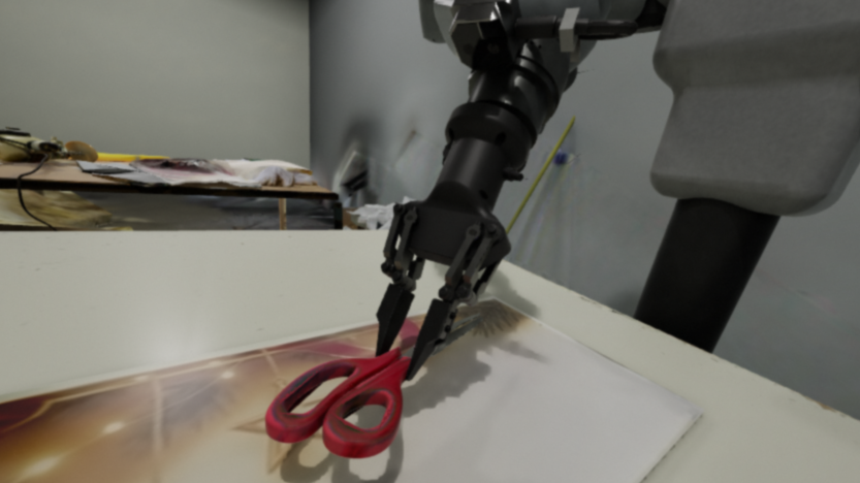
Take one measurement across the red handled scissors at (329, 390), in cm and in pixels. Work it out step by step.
Actual size ≈ 6.9 cm
Edges: (289, 383), (402, 405)
Apparent size = √((402 − 289)² + (405 − 383)²) = 115 px
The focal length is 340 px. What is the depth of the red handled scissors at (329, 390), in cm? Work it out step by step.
Distance = focal length × actual size ÷ apparent size = 340 × 6.9 ÷ 115 = 20.4 cm
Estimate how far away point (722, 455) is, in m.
0.277
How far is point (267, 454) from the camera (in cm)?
21.4
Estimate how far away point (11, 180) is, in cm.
95.1
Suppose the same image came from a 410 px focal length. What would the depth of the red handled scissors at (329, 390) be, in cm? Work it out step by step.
Distance = focal length × actual size ÷ apparent size = 410 × 6.9 ÷ 115 = 24.6 cm
